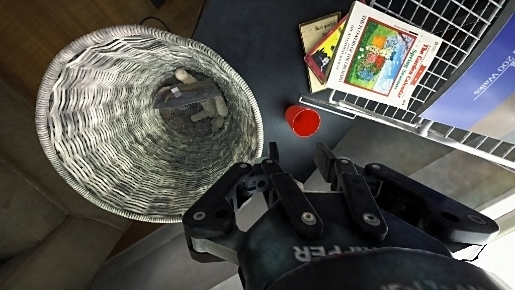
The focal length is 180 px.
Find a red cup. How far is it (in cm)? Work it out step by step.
Position in the image: (301, 115)
Edges: (285, 115), (318, 127)
Size in the image = √((318 - 285)² + (127 - 115)²) = 35 px
True size ≈ 10.2 cm
Distance = focal length · true size / size in the image = 180 · 10.2 / 35 = 52.5 cm
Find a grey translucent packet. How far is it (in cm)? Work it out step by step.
Position in the image: (177, 95)
Edges: (154, 102), (215, 86)
Size in the image = √((215 - 154)² + (102 - 86)²) = 63 px
True size ≈ 15.1 cm
Distance = focal length · true size / size in the image = 180 · 15.1 / 63 = 43.1 cm
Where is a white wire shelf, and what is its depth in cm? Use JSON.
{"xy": [482, 153], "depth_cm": 18.1}
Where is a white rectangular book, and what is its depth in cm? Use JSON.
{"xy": [378, 44], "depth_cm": 30.9}
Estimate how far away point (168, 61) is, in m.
0.304
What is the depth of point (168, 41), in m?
0.193
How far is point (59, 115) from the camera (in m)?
0.228
